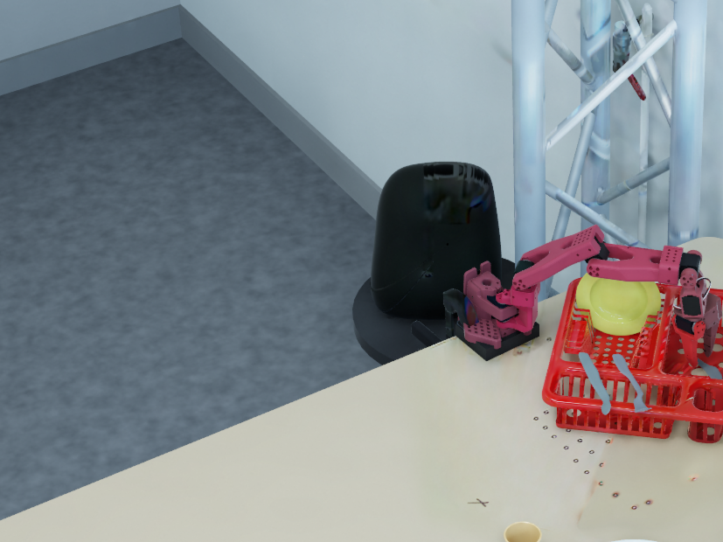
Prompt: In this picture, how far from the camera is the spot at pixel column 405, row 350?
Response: Looks like 3.45 metres.

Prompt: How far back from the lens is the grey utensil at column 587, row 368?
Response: Close to 2.93 metres.

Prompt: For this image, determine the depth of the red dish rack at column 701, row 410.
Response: I'd estimate 2.85 metres.

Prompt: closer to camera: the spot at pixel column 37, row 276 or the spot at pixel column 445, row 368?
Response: The spot at pixel column 445, row 368 is closest.

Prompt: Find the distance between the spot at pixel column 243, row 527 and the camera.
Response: Depth: 2.80 metres.

